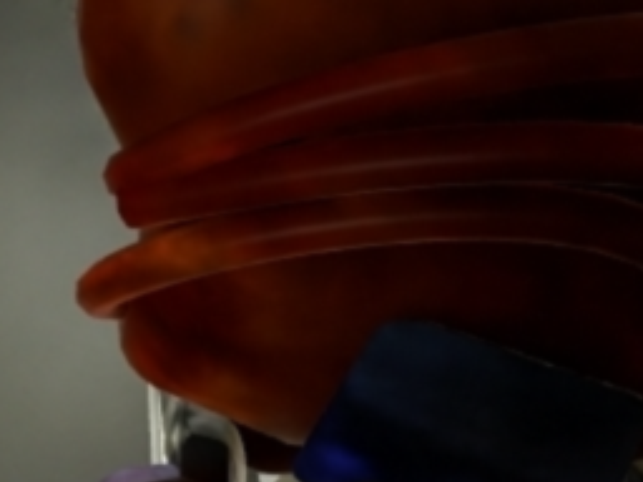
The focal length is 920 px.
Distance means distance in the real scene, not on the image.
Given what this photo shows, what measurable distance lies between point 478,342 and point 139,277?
3.8 centimetres

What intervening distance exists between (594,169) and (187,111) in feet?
0.13

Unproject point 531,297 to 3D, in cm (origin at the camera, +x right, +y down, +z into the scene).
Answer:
(2.4, 0.7, 10.8)

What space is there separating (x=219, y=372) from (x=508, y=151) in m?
0.05

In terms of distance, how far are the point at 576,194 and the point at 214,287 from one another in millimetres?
43

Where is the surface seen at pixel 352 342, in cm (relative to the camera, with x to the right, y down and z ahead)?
(0.4, 1.2, 11.2)

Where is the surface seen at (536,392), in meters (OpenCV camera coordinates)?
(0.024, 0.017, 0.107)

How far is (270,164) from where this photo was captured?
9.2 cm

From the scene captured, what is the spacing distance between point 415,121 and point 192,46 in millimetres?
24

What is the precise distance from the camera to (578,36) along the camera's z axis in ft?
0.28

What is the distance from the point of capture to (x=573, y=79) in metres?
0.09

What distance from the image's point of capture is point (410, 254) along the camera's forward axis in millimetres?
104

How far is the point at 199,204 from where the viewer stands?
0.312 feet

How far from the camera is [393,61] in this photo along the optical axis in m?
0.09

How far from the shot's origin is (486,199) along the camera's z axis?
0.09 m

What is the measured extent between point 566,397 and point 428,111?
0.122 feet

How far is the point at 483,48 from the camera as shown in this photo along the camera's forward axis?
8.5 centimetres

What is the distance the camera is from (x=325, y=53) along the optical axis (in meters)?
0.09
